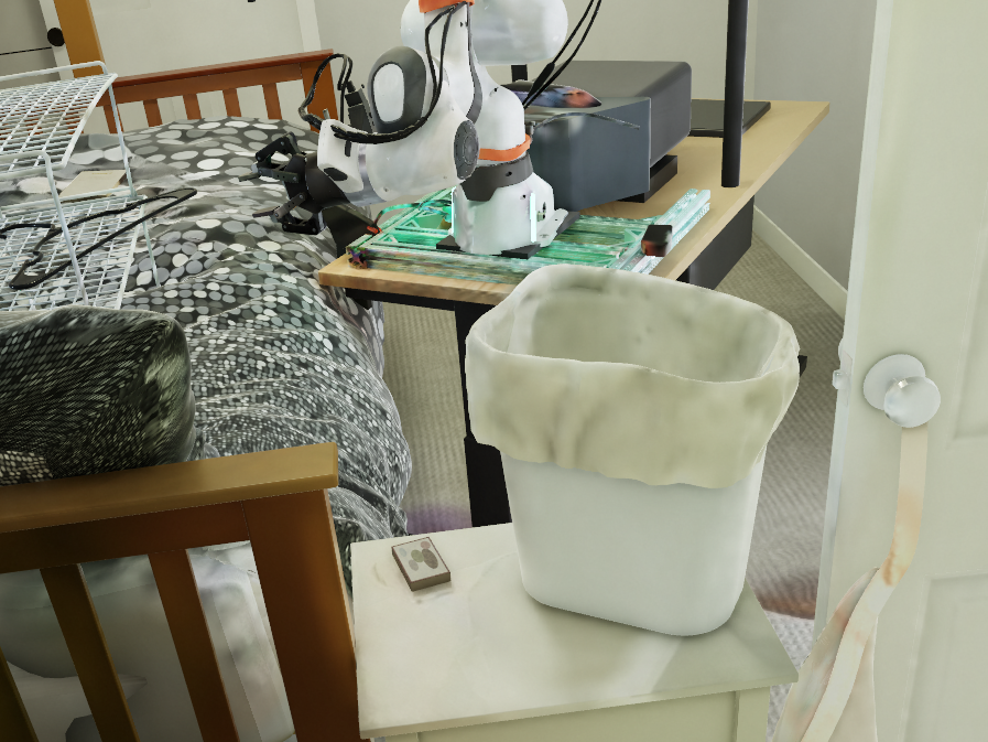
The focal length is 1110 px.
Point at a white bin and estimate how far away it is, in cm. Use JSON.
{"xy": [660, 400], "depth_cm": 89.4}
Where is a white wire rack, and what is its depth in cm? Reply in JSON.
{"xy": [32, 216], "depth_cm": 175.5}
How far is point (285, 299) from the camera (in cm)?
180.2
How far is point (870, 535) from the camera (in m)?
1.25
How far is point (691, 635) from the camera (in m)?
1.06
